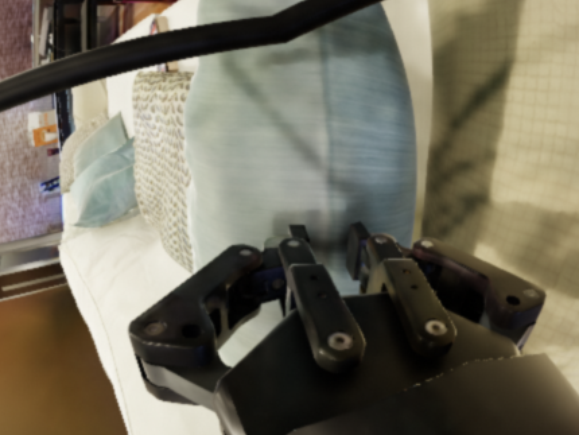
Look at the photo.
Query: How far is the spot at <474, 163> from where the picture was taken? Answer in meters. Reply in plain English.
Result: 0.170 m from the camera.
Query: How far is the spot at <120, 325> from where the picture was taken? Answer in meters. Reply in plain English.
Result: 0.601 m from the camera.
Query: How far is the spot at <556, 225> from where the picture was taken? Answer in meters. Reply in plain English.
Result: 0.123 m from the camera.
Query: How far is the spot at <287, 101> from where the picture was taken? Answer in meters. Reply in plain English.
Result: 0.124 m from the camera.
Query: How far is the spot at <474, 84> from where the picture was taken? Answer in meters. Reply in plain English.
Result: 0.163 m from the camera.
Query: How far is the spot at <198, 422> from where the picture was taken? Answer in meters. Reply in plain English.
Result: 0.413 m from the camera.
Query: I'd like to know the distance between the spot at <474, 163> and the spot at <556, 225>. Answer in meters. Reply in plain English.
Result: Just about 0.063 m.
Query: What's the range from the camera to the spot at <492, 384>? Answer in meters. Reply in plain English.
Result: It's 0.036 m away.
